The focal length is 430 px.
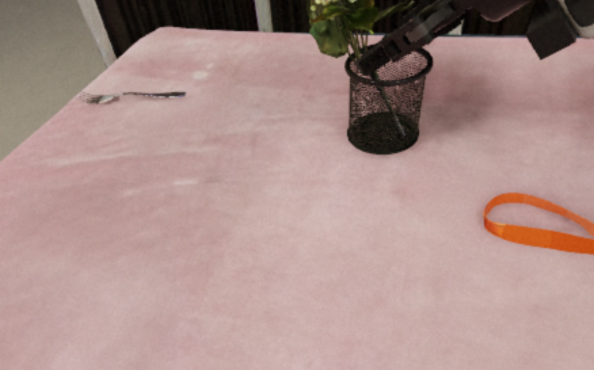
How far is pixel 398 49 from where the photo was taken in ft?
1.440

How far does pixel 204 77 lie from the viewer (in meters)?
0.702

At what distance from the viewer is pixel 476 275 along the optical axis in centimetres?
38.6

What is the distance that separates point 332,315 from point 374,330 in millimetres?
36

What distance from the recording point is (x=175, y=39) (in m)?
0.816

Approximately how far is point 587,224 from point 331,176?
23.8cm

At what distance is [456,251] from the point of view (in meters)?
0.407

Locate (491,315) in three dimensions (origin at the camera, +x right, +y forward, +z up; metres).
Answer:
(0.153, 0.358, -0.105)

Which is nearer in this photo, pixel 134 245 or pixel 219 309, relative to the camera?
pixel 219 309

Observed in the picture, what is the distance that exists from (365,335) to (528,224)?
0.637 ft

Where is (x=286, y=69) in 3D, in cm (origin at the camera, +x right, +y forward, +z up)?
(-2.1, 69.1, 18.2)

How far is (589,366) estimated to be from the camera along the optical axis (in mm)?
324

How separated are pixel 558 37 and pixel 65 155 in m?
0.577

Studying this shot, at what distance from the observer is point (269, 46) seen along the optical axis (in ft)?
2.438

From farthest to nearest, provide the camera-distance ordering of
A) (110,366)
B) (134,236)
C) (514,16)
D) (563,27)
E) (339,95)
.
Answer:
1. (514,16)
2. (339,95)
3. (134,236)
4. (563,27)
5. (110,366)

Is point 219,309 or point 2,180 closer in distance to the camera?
point 219,309

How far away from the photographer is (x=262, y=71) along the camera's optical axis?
0.697 meters
